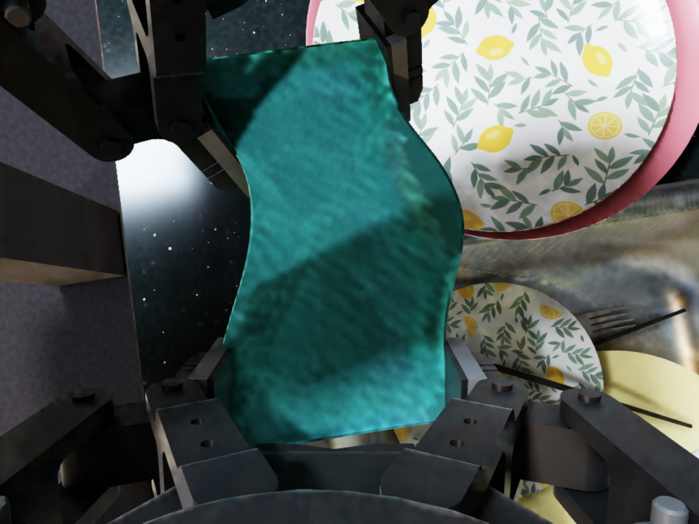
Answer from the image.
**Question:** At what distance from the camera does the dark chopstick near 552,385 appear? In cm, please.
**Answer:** 51.1

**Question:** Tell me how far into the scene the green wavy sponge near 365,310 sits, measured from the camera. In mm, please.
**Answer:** 165

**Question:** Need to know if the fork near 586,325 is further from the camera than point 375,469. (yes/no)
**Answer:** Yes

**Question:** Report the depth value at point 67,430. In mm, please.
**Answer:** 110

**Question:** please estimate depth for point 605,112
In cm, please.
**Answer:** 31.1

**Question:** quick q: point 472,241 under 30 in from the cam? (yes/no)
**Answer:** Yes

